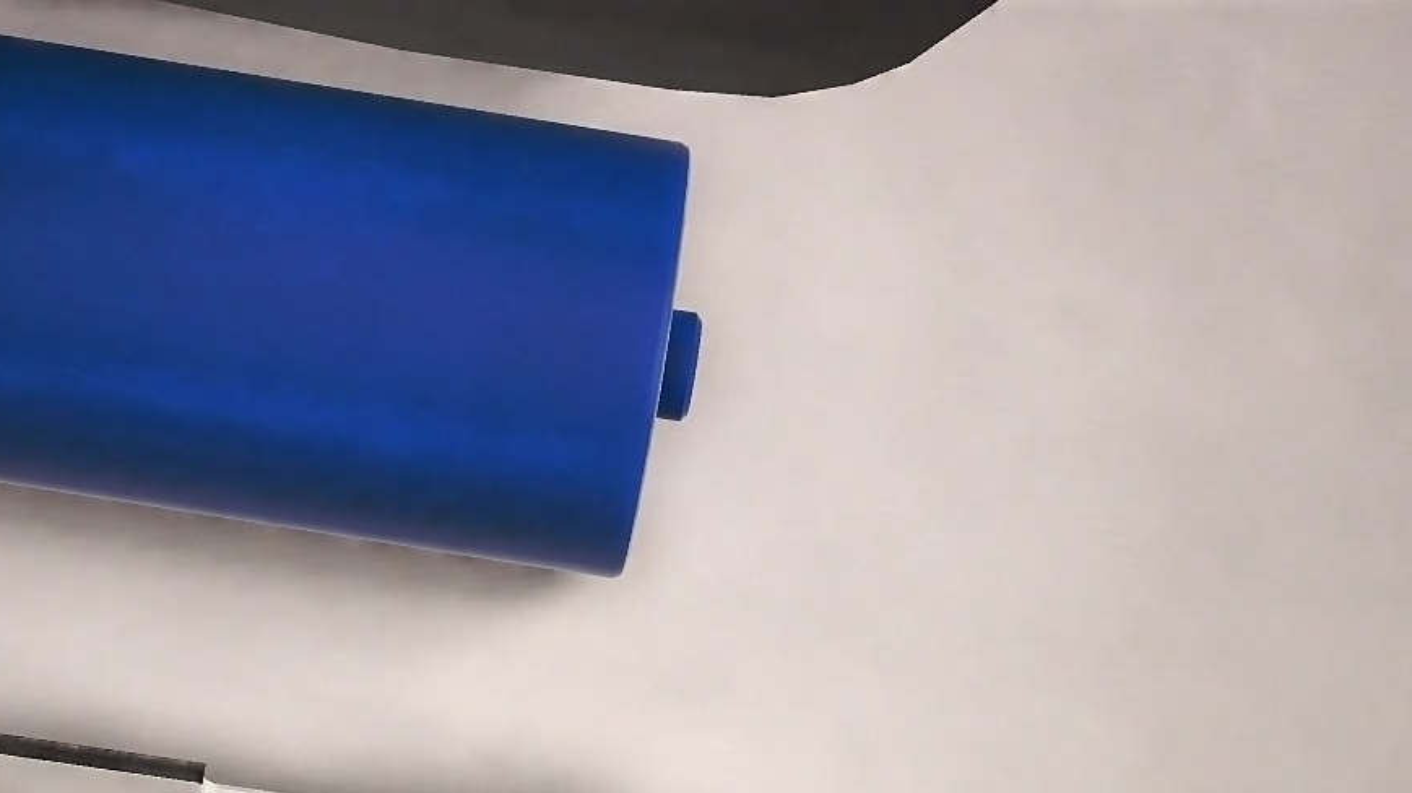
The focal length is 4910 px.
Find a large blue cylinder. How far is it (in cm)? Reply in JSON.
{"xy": [168, 285], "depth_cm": 35.2}
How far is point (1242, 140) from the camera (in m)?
0.401
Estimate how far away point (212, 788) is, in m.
0.359
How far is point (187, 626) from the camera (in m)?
0.375
